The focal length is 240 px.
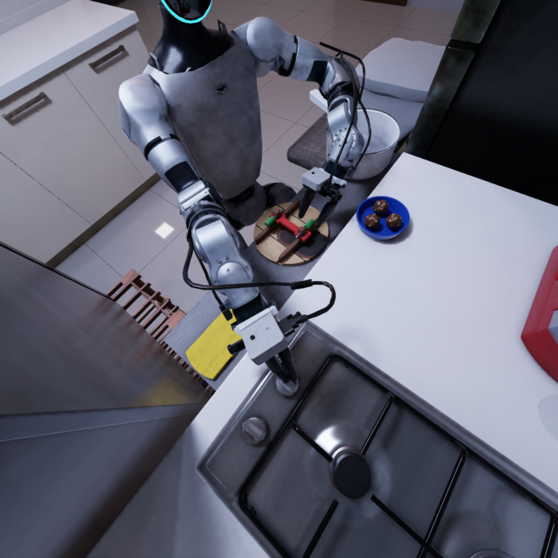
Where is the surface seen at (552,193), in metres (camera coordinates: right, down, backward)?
(0.665, -0.208, -0.593)

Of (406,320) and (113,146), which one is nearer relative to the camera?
(406,320)

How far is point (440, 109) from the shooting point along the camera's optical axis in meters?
0.60

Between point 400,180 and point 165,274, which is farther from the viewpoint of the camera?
point 165,274

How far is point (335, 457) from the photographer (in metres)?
0.34

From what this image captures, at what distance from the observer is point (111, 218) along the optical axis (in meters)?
1.76

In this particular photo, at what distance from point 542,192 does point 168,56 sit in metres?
0.88

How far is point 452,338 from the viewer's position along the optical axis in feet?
1.34

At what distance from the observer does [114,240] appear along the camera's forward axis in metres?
1.69

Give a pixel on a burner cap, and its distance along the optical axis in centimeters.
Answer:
[348, 468], 32.1 centimeters

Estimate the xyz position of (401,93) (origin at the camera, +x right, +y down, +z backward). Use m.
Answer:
(0.575, -0.870, -1.145)

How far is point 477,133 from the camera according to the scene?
23.44 inches

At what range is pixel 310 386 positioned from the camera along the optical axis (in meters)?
0.39

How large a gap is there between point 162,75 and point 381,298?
1.784ft

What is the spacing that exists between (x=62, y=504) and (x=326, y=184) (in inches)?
23.57

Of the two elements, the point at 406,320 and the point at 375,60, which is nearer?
the point at 406,320

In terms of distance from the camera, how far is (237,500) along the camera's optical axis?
34.4 centimetres

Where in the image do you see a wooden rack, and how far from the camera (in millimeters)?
[130, 279], 738 millimeters

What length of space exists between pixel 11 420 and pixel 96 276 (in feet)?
5.63
